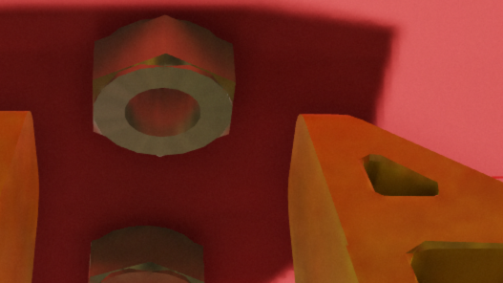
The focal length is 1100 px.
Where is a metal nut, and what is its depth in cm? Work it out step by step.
Position in the image: (198, 79)
Opposite edges: (92, 86), (234, 86)
Apparent span = 234 - 92 = 142 px
True span ~ 1.3 cm
Depth = focal length * true span / apparent span = 1100 * 1.3 / 142 = 10.1 cm
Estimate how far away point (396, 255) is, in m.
0.078
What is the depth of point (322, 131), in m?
0.094
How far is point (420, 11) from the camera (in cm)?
10.4
